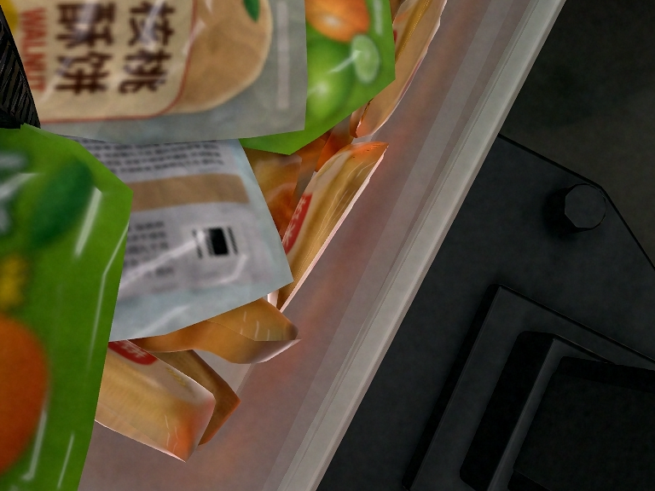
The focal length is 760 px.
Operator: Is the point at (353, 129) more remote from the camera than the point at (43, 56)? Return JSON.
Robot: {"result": true}
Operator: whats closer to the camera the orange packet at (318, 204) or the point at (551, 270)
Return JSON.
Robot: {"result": "orange packet at (318, 204)"}
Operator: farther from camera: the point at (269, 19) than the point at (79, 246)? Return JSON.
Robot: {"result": true}
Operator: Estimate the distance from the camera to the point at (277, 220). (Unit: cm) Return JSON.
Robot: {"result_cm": 35.5}
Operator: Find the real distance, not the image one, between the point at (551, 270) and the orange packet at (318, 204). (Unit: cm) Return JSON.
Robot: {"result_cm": 62.1}
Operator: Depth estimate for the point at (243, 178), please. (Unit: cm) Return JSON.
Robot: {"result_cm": 32.0}
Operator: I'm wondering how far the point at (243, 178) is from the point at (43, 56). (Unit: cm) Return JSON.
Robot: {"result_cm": 9.1}
